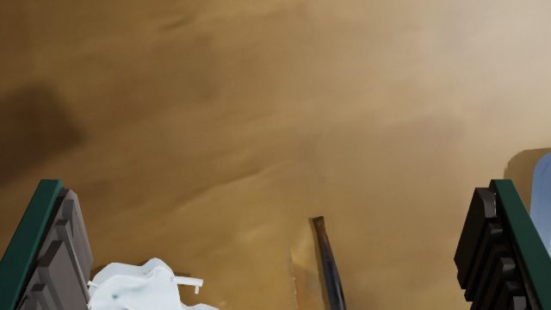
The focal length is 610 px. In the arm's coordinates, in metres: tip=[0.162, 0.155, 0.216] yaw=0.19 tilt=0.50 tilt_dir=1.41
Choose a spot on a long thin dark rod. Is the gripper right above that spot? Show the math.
Long thin dark rod: pixel (331, 275)
Where the gripper would land: (219, 114)
Gap right in the image ≈ 0.047 m
Gap up in the image ≈ -0.072 m
Image right, in the arm's axes = (cos(yaw), sin(yaw)) = (cos(0.19), sin(0.19)) = (0.982, 0.189)
Image up, in the arm's axes = (-sin(yaw), cos(yaw)) = (-0.189, 0.982)
Move = gap right · image right + gap up · image up = 0.047 · (0.982, 0.189) + (-0.072) · (-0.189, 0.982) = (0.060, -0.062) m
Goal = tip + move = (0.162, 0.155) + (0.060, -0.062) = (0.222, 0.093) m
Length of the move = √(0.060² + (-0.062)²) = 0.086 m
Lined up (within 0.02 m)? 0.086 ≥ 0.02, so no
